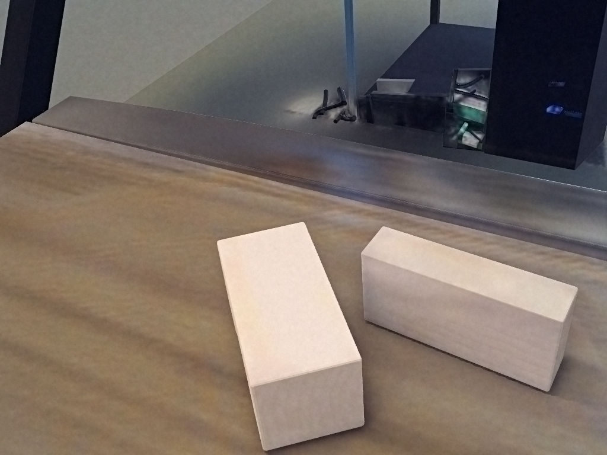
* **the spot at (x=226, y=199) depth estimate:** 28.4 cm
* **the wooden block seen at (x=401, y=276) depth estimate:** 19.9 cm
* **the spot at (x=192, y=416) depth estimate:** 19.7 cm
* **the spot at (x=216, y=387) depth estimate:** 20.5 cm
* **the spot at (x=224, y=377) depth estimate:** 20.8 cm
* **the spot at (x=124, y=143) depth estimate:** 32.8 cm
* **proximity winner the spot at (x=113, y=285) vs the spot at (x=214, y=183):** The spot at (x=113, y=285)
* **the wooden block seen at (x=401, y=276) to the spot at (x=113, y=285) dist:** 11.0 cm
